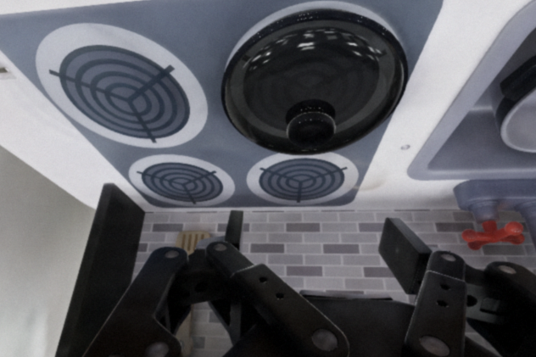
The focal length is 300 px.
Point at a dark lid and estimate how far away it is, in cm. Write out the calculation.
Location: (317, 75)
Edges: (231, 123), (397, 40)
Apparent size = √((397 − 231)² + (123 − 40)²) = 186 px
True size ≈ 10.9 cm
Depth = focal length × true size / apparent size = 300 × 10.9 / 186 = 17.6 cm
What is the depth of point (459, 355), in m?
0.069
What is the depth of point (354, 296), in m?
0.097
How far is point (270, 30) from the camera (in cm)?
15.8
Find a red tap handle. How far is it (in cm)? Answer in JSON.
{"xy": [510, 229], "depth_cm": 26.8}
